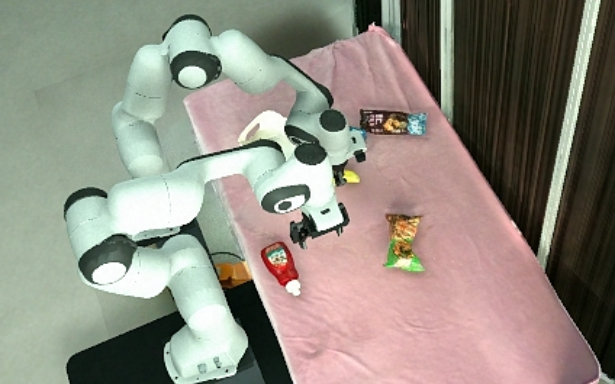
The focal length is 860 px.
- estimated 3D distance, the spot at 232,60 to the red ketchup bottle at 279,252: 0.59 m
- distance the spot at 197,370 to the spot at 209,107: 0.96 m
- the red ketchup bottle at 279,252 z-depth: 2.42 m
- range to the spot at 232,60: 2.11 m
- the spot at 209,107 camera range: 2.84 m
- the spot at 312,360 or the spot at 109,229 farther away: The spot at 312,360
